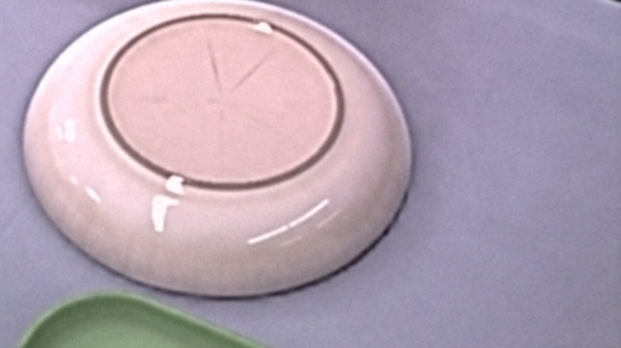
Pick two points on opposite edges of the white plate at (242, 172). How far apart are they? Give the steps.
True size ≈ 17.4 cm
Opposite edges: (24, 146), (410, 146)
Size in the image = 410 - 24 = 386 px
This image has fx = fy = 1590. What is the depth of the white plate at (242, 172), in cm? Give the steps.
Distance from the camera = focal length * true size / size in the image = 1590 * 17.4 / 386 = 71.7 cm
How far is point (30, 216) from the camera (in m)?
0.702
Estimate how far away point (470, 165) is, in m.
0.739
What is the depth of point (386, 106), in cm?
73.3
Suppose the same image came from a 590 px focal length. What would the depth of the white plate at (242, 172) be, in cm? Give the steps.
Distance from the camera = focal length * true size / size in the image = 590 * 17.4 / 386 = 26.6 cm
